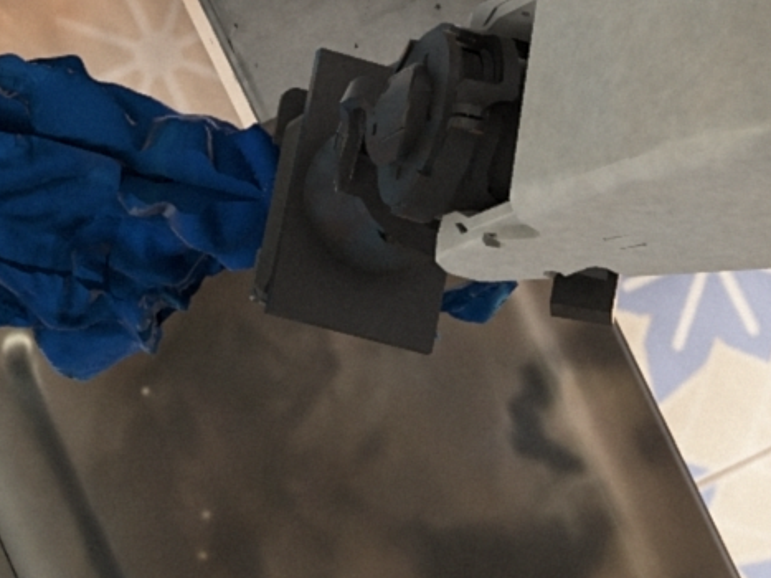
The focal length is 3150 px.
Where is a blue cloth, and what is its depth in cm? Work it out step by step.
Location: (65, 220)
Edges: (6, 326), (72, 54)
Size in pixels = sqrt((72 - 6)^2 + (326 - 54)^2) = 280 px
Real size: about 11.1 cm
Depth = focal length * real size / size in pixels = 3150 * 11.1 / 280 = 124.9 cm
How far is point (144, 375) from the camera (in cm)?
135.3
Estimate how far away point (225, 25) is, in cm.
227.4
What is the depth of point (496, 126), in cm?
102.7
